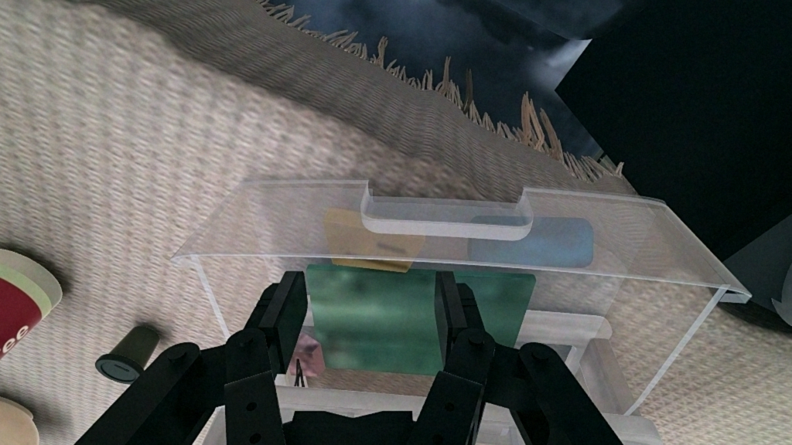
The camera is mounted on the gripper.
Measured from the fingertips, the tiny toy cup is 0.193 m away.
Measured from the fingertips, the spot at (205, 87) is 0.114 m away.
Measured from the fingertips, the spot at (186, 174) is 0.113 m away.
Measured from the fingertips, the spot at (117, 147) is 0.144 m away.
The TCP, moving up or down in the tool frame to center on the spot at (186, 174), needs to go 0.036 m up.
